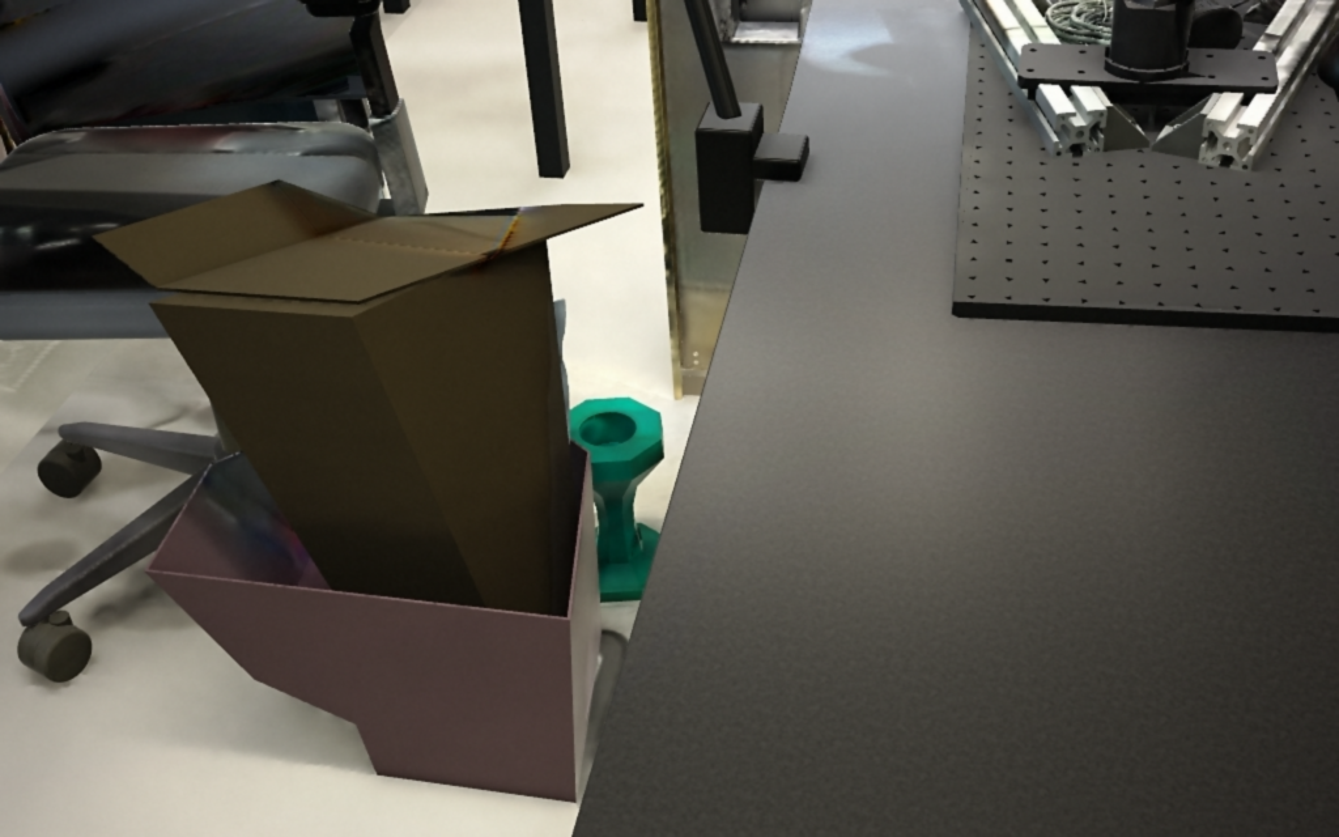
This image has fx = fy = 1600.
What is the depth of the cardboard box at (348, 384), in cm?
166.9
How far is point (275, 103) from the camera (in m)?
1.987
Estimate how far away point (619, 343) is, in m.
2.398
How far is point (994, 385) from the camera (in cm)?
104.5
